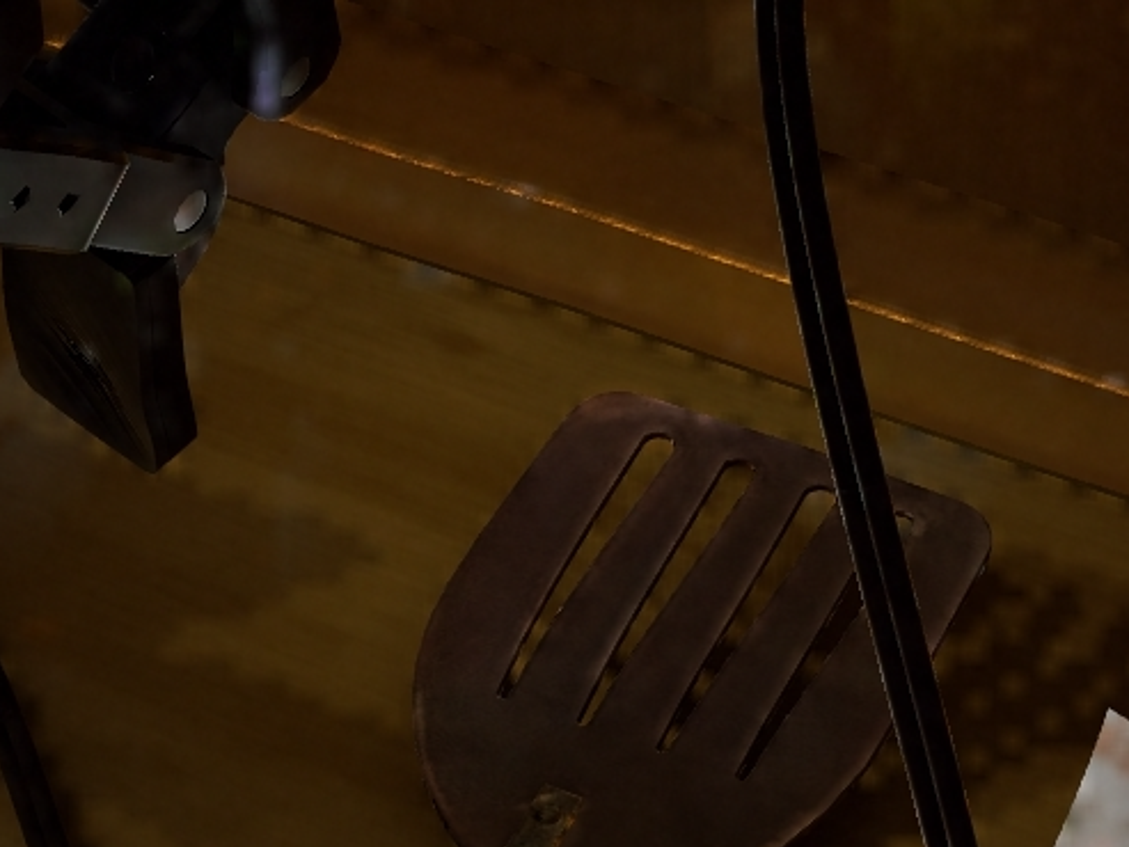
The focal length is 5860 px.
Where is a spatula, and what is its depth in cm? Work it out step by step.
Position in the image: (630, 822)
Opposite edges: (412, 717), (835, 612)
Size in pixels = √((835 − 412)² + (717 − 612)²) = 436 px
Actual size ≈ 6.3 cm
Depth = focal length × actual size / size in pixels = 5860 × 6.3 / 436 = 84.7 cm
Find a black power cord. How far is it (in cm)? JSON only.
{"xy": [887, 632], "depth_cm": 64.5}
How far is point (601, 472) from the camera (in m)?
0.861
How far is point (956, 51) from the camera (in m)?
0.949
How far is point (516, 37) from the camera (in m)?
1.003
